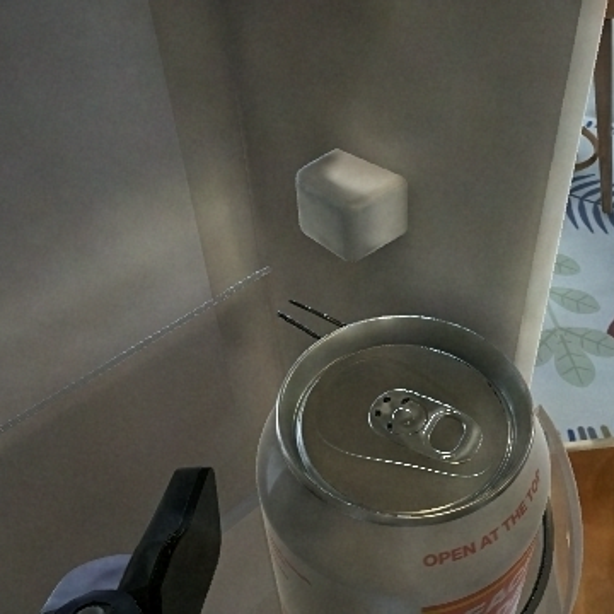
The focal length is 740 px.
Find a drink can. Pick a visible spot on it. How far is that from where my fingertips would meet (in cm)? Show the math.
Where the fingertips would meet: at (426, 472), depth ~ 16.2 cm
Drink can: at (406, 428), depth ~ 15.5 cm
Forward = object depth - fingertip depth = 15.5 - 16.2 = -0.7 cm
Right of the fingertips ~ -0.4 cm
Down from the fingertips ~ -1.1 cm
Straight-line distance = sqrt(forward**2 + right**2 + down**2) = sqrt((-0.7)**2 + (-0.4)**2 + (-1.1)**2) = 1.4 cm
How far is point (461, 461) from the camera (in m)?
0.150
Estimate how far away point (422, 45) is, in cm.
14.2
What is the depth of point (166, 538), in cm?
12.2
